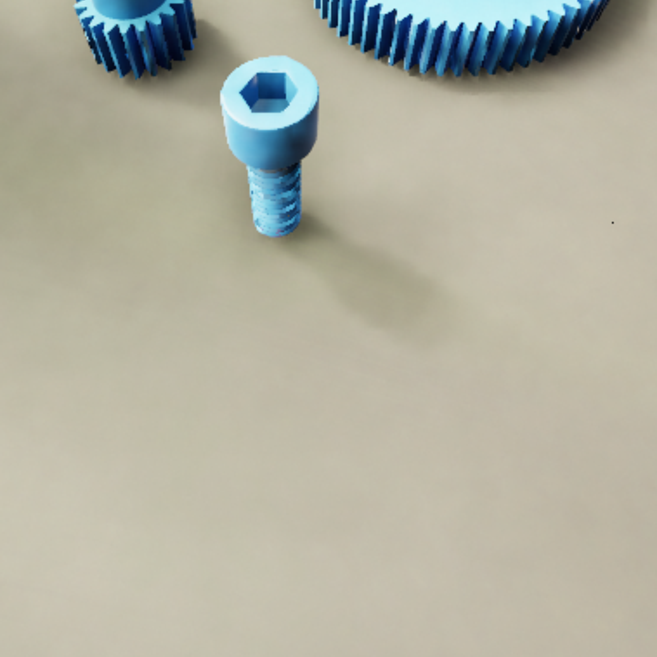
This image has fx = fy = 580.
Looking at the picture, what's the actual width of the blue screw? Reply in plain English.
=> The breadth of the blue screw is about 12 millimetres.
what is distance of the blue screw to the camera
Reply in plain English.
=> The blue screw sits 82 millimetres from the camera.
